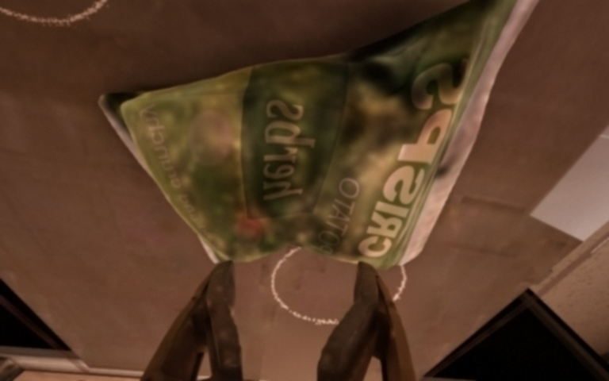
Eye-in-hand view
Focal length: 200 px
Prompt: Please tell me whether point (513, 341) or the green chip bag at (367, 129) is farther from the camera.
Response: Point (513, 341)

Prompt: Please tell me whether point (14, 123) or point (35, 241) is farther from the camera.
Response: Point (35, 241)

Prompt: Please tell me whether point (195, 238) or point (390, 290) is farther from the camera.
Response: Point (390, 290)

